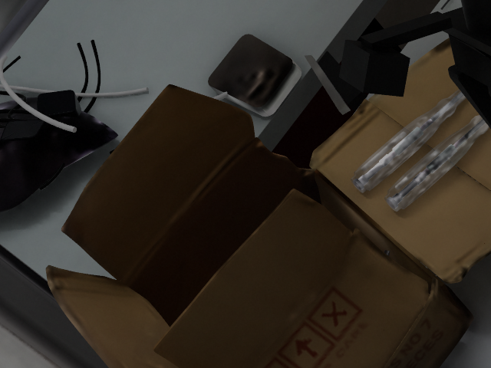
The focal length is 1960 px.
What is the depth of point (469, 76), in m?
1.142
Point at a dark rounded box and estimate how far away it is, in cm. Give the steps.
Location: (250, 75)
Endpoints: (235, 103), (275, 49)
Size in pixels = sqrt((275 - 235)^2 + (103 - 49)^2) = 67 px
Actual size ≈ 5.1 cm
Depth = focal length * actual size / size in pixels = 1960 * 5.1 / 67 = 149.2 cm
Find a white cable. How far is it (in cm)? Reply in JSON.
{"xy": [22, 103], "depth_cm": 143.7}
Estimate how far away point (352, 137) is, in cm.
135.1
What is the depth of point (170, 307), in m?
1.354
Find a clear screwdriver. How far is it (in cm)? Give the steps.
Location: (377, 161)
Endpoints: (400, 130), (417, 150)
Size in pixels = sqrt((417 - 400)^2 + (150 - 130)^2) = 26 px
Actual size ≈ 1.8 cm
Depth = focal length * actual size / size in pixels = 1960 * 1.8 / 26 = 135.7 cm
